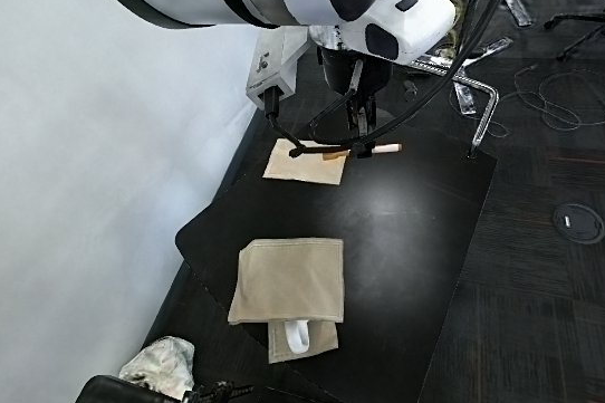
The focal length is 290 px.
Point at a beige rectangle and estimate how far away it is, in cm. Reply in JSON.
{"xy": [303, 281], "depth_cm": 35.8}
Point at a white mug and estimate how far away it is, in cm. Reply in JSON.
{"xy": [301, 345], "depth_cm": 34.8}
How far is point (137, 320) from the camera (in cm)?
127.1
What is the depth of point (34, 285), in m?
0.88
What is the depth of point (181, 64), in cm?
132.4
